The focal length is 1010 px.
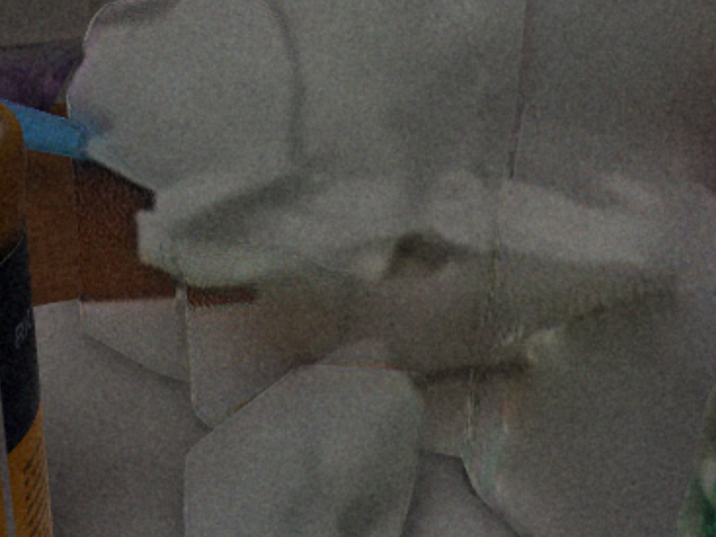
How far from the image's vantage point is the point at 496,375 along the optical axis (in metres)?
0.408

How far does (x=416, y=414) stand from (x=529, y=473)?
0.167 feet

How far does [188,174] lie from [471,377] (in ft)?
0.507

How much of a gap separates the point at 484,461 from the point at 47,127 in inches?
10.20

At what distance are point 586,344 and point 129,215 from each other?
0.229 meters

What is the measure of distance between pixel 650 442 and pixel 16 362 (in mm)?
209

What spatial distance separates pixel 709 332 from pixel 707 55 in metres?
0.083

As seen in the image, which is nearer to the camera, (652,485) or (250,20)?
(652,485)

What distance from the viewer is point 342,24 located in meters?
0.461

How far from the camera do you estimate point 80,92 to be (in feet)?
1.615

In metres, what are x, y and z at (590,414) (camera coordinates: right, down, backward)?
(0.084, 0.053, -0.365)

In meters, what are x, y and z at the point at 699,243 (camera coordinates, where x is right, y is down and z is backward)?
(0.104, -0.008, -0.311)

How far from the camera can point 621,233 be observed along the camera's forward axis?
1.109 feet

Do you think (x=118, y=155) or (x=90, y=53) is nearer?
(x=118, y=155)

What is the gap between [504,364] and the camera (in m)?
0.403

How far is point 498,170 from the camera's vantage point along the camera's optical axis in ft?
1.406

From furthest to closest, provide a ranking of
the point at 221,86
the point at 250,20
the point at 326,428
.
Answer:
the point at 250,20 > the point at 221,86 > the point at 326,428

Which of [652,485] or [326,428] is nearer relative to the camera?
[652,485]

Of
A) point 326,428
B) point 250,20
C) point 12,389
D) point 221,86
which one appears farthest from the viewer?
point 250,20

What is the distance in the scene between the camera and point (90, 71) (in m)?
0.504

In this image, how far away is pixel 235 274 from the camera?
42.6cm

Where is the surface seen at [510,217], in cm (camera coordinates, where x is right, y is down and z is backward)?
(5.7, -1.9, -38.7)

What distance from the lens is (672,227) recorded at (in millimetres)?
320
